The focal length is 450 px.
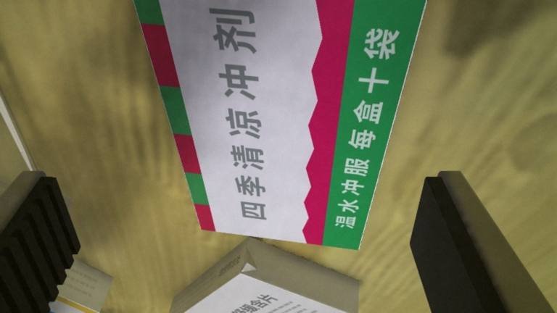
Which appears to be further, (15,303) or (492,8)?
(492,8)

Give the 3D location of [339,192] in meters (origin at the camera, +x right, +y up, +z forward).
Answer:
(0.022, -0.013, 0.164)

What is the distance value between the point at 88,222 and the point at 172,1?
186mm

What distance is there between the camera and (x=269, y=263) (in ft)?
0.788

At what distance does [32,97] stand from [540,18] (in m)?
0.179

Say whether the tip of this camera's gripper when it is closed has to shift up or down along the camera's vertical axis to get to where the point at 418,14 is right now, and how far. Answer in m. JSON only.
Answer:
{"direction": "up", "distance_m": 0.037}

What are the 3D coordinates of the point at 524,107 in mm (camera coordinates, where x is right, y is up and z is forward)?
(80, 16, 146)

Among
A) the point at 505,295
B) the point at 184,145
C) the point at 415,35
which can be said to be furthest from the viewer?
the point at 184,145

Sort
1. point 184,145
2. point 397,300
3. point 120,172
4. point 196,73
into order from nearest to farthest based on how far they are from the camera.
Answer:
point 196,73 → point 184,145 → point 120,172 → point 397,300

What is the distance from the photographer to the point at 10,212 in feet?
0.268

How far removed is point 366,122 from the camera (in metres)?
0.134

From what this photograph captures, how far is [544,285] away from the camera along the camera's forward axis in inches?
9.26

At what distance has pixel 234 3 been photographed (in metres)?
0.109

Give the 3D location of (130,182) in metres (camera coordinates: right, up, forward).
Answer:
(-0.072, -0.013, 0.219)

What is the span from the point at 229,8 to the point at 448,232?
2.85 inches

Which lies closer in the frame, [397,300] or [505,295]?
[505,295]

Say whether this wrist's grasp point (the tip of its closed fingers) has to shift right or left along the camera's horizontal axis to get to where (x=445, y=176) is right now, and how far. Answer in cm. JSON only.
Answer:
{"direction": "right", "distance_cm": 4.1}

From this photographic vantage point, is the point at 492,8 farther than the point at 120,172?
No

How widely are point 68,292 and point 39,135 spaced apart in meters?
0.141

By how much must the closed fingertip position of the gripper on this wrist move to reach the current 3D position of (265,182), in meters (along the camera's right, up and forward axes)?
(0.003, -0.005, 0.059)

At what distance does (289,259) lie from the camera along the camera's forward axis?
0.813 feet

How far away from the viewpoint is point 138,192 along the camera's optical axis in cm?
22.5

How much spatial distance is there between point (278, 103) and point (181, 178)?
9.1 centimetres

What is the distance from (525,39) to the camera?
127 millimetres

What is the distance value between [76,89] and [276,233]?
0.099 meters

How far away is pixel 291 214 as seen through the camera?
18.2 centimetres

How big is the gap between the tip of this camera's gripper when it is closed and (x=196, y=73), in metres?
0.039
